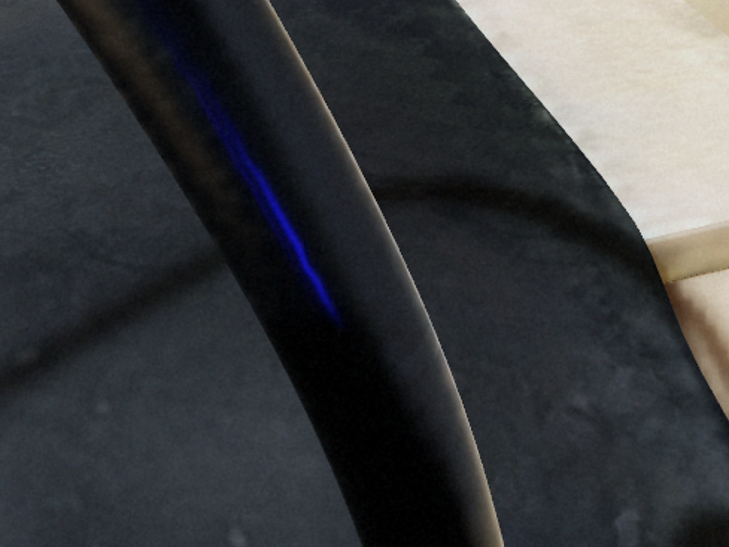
[INFO] foreground pick, the surface at (386, 198) vs the black gooseneck fixture seen at (404, 470): the black gooseneck fixture seen at (404, 470)
[INFO] the surface at (76, 309) depth (from camera): 25.3cm
[INFO] camera depth of the surface at (79, 401): 23.6cm
[INFO] the surface at (140, 373) depth: 24.1cm
[INFO] the surface at (568, 450) distance from lens: 23.8cm
[INFO] the surface at (166, 429) depth value: 23.6cm
